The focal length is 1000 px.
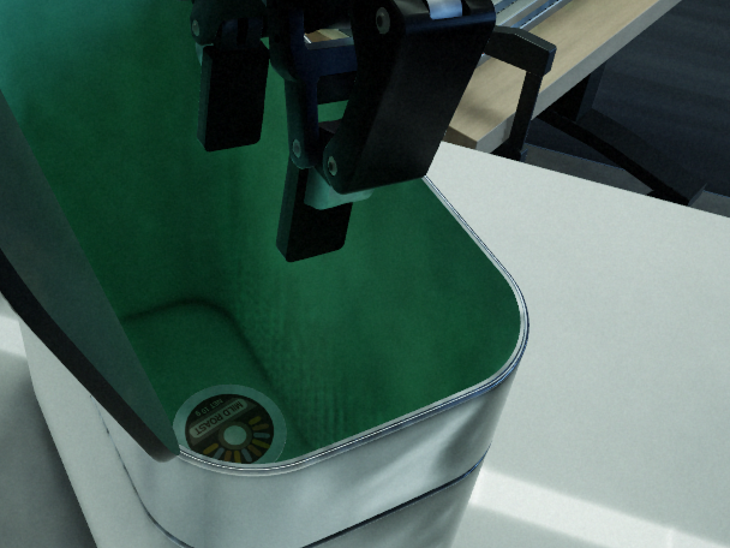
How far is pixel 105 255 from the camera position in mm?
506

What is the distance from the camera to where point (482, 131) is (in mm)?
862

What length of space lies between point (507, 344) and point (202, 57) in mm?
135

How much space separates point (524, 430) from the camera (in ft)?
1.748

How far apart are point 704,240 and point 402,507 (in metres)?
0.415

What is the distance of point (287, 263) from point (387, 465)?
7.60 inches

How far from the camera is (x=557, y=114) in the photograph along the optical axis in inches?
75.28

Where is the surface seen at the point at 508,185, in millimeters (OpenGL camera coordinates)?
(95, 59, -669)

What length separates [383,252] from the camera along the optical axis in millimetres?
370

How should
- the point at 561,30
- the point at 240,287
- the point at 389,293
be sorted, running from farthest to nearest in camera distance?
the point at 561,30, the point at 240,287, the point at 389,293

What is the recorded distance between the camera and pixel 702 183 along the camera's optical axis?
73.18 inches

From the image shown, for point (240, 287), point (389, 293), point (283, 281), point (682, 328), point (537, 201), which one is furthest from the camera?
point (537, 201)

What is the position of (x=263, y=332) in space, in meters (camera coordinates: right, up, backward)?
(-0.052, -0.030, -0.513)

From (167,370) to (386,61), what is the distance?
1.079 feet

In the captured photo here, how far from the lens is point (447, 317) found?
342 millimetres

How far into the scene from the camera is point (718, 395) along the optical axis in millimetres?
564

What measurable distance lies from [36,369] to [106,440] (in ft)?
0.515

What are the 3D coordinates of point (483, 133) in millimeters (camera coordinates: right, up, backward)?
(101, 119, -860)

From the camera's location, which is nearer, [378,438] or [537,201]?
[378,438]

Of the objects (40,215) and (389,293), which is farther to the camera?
(389,293)

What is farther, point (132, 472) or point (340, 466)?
point (132, 472)

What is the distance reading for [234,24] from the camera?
31.9 cm
